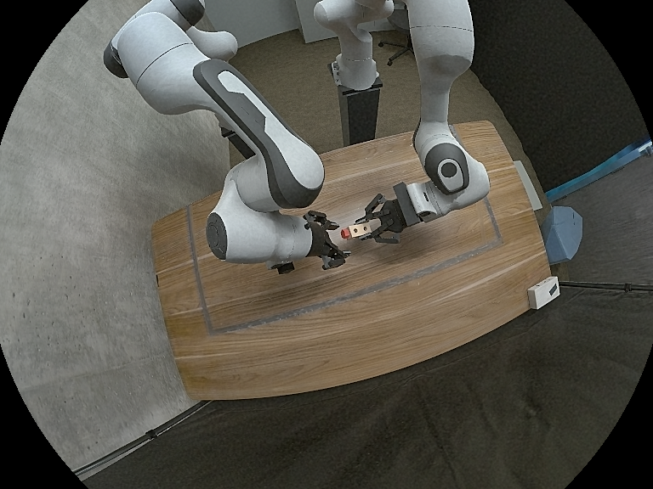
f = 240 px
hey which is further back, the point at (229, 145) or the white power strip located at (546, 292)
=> Given the point at (229, 145) and the white power strip located at (546, 292), the farther one from the lens is the point at (229, 145).
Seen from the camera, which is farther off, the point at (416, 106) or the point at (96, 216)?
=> Comparing how far the point at (416, 106) and the point at (96, 216) are from the camera, the farther is the point at (416, 106).
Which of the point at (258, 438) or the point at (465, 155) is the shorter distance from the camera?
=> Of the two, the point at (258, 438) and the point at (465, 155), the one nearest the camera is the point at (465, 155).
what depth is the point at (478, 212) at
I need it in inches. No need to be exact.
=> The distance between the camera and the point at (478, 212) comes out to 26 inches.
